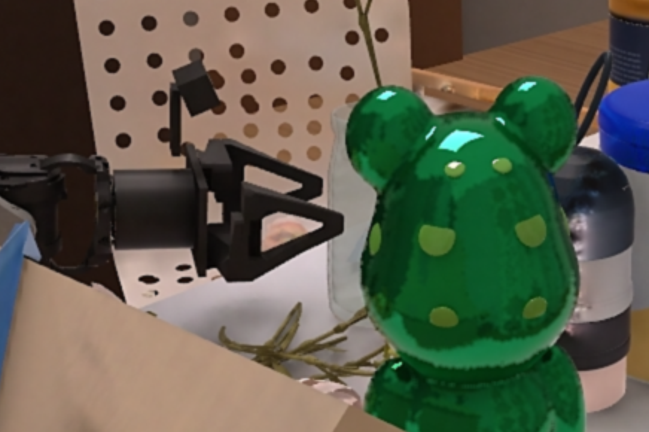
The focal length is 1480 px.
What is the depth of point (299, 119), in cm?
205.2
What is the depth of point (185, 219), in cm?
103.1
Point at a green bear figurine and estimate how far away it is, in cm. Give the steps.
Location: (490, 353)
Edges: (360, 294), (578, 288)
Apparent size = √((578 − 360)² + (294 − 288)²) = 218 px
Real size ≈ 10.8 cm
Depth = focal length × real size / apparent size = 1480 × 10.8 / 218 = 73.3 cm
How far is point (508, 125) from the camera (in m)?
0.731
